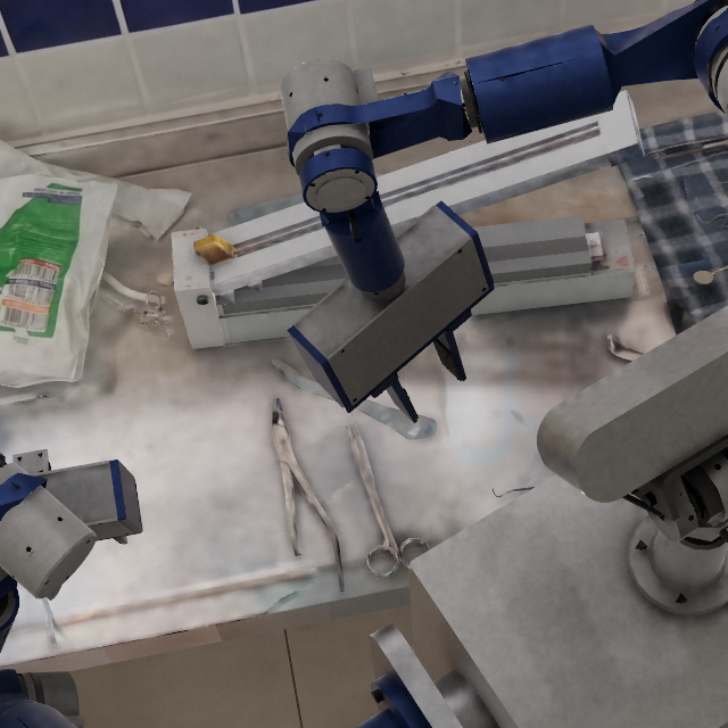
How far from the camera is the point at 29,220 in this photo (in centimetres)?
149.2

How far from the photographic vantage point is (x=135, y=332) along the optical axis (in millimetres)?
1536

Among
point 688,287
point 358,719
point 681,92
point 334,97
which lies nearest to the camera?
point 334,97

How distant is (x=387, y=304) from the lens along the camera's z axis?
1.185m

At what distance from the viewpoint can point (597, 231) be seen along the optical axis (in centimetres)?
150.2

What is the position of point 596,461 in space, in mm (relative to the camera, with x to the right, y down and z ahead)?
(115, 48, 797)

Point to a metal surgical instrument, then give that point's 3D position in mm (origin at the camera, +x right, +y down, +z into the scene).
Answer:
[283,435], at (-73, 65, 1467)

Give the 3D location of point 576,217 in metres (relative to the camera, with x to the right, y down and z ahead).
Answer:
(0.196, -0.135, 1.488)

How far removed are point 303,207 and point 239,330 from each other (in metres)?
0.145

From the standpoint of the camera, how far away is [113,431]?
1.488 meters

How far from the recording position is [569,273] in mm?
1476

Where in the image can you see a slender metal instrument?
(354, 445)

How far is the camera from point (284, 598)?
139.9cm

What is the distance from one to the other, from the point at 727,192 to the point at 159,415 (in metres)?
0.591

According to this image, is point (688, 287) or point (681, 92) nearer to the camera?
point (688, 287)

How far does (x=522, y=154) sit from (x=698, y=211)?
28.7 centimetres

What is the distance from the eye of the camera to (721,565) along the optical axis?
0.939 meters

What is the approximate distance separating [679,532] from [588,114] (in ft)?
1.158

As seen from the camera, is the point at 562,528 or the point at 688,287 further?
the point at 688,287
